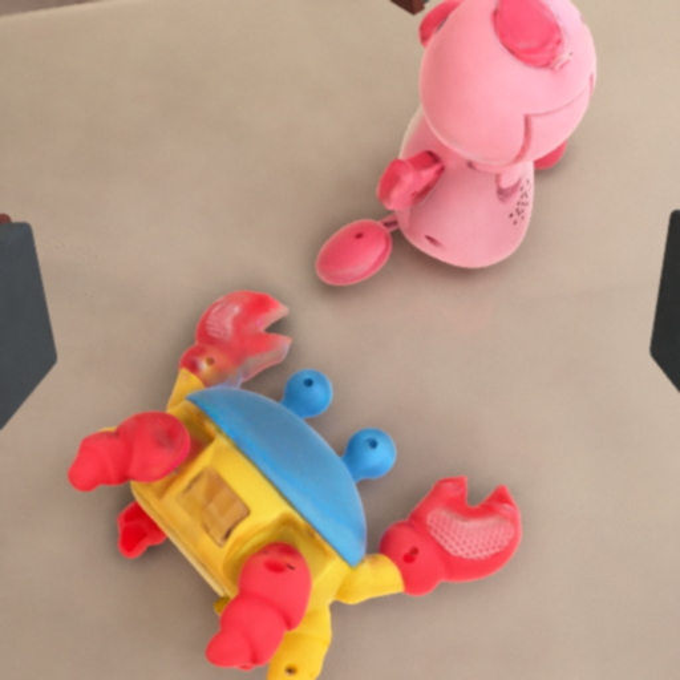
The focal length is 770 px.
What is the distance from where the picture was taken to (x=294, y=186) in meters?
0.419

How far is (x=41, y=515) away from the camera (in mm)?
369

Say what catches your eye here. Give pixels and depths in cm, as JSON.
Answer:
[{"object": "pink toy animal", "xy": [437, 185], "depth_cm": 34.4}]

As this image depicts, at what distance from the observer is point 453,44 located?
273mm

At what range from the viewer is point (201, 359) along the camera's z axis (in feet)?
1.144

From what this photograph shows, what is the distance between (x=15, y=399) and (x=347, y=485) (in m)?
0.228

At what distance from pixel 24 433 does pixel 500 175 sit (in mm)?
258

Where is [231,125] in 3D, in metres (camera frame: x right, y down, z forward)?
(-0.061, -0.120, 0.432)

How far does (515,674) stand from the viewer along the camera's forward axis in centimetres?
34.1

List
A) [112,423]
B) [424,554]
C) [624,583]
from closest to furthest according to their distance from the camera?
[424,554]
[624,583]
[112,423]

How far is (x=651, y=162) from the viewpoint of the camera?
1.370 ft

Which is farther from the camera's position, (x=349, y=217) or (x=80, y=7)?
(x=80, y=7)

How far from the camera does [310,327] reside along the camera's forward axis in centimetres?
39.4

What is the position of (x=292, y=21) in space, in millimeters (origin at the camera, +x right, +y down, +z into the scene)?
(-28, -187, 453)

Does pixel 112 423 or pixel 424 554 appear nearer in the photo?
pixel 424 554

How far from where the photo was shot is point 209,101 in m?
0.438

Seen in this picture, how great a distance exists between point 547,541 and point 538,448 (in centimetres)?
4.3

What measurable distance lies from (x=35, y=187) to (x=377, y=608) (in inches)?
11.27
